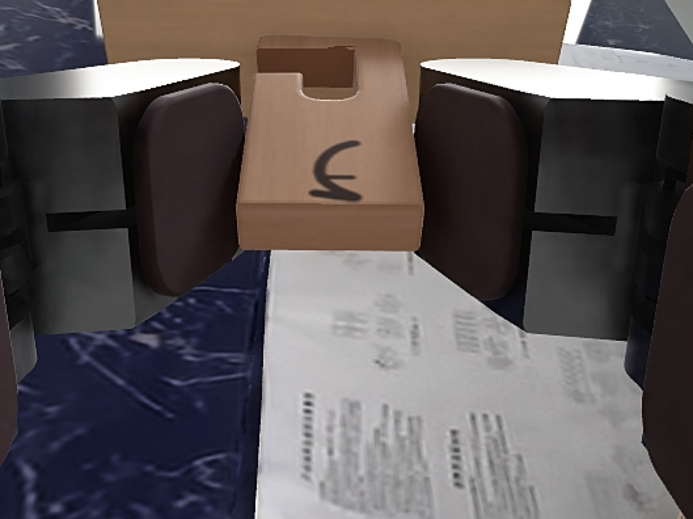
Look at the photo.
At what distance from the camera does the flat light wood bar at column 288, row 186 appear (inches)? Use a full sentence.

The flat light wood bar at column 288, row 186 sits 4.8 in from the camera.

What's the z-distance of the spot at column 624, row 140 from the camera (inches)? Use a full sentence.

The range from the camera to the spot at column 624, row 140 is 4.1 in.

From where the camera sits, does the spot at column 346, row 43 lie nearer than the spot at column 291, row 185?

nope

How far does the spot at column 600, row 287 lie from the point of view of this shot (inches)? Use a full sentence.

The spot at column 600, row 287 lies at roughly 4.4 in from the camera.

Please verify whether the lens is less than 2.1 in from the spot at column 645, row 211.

nope

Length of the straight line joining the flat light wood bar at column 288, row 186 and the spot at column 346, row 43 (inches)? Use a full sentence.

The distance from the flat light wood bar at column 288, row 186 to the spot at column 346, row 43 is 1.9 in.

